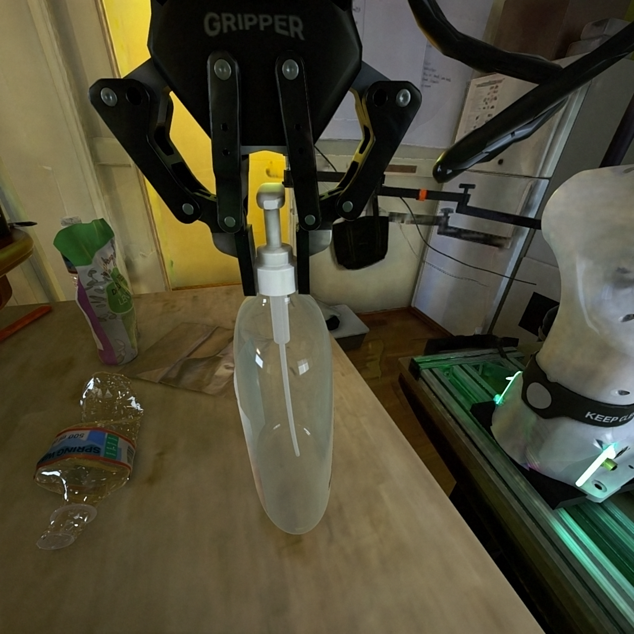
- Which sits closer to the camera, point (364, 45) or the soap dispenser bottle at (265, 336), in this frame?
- The soap dispenser bottle at (265, 336).
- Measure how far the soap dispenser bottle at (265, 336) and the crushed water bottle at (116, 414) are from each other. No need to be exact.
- 32 cm.
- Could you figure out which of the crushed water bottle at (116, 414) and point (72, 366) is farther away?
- Point (72, 366).
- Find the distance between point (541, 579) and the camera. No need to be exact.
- 38 cm.
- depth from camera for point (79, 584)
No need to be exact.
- 23 cm.
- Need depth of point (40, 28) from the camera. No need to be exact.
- 115 cm.
